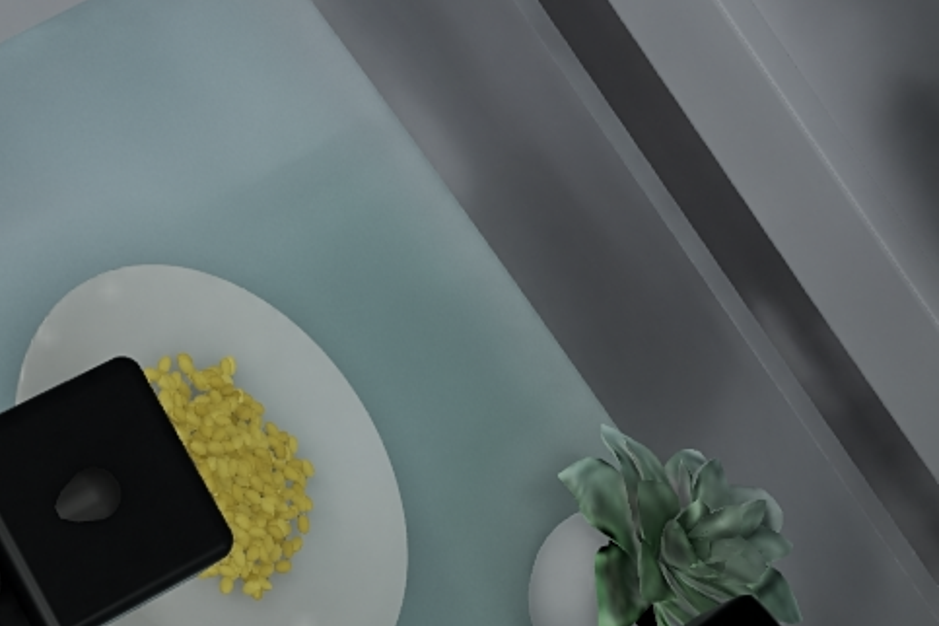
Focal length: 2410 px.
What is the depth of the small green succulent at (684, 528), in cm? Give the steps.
Physical span ≈ 9.3 cm
Edge pixels: (529, 588), (771, 496)
Span in the image = √((771 − 529)² + (588 − 496)²) = 259 px
Distance = focal length × physical span / span in the image = 2410 × 9.3 / 259 = 86.5 cm
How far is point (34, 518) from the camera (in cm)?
42.3
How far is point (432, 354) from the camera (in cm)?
87.9
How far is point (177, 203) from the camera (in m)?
0.828
